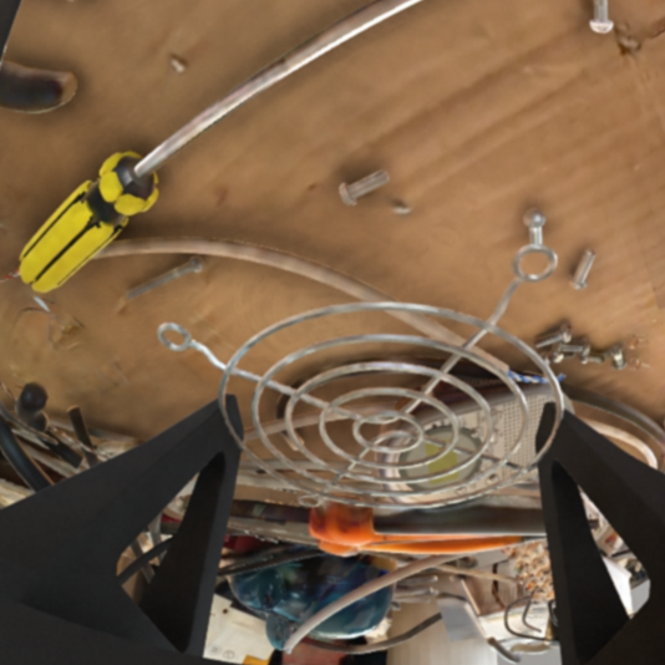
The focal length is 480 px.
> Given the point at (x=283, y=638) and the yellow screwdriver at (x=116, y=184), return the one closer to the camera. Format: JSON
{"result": "yellow screwdriver at (x=116, y=184)"}
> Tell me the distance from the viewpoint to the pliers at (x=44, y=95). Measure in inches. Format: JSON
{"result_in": 4.3}
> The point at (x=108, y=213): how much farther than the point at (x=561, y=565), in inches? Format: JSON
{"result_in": 1.6}
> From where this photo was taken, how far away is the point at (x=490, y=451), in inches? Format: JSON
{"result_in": 7.5}
